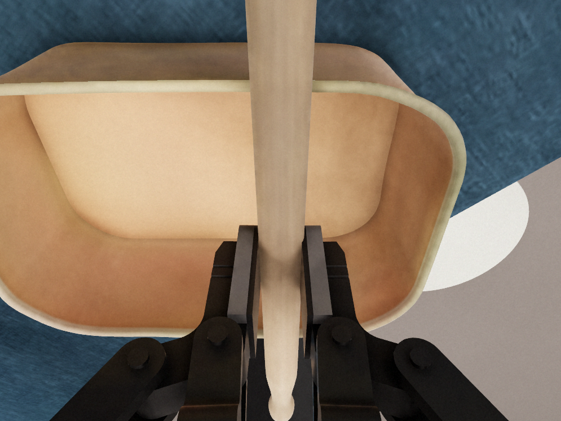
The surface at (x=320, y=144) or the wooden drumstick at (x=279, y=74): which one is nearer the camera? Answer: The wooden drumstick at (x=279, y=74) is in front.
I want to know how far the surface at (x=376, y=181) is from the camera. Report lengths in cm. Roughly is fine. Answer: Maybe 19cm.
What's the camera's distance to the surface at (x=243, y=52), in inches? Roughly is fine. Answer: It's about 6in away.
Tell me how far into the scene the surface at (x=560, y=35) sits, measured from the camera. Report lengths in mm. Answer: The camera is 151mm from the surface at (x=560, y=35).
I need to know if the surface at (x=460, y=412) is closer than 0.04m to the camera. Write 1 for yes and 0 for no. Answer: 0
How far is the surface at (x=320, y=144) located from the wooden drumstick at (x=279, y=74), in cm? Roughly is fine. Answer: approx 9cm
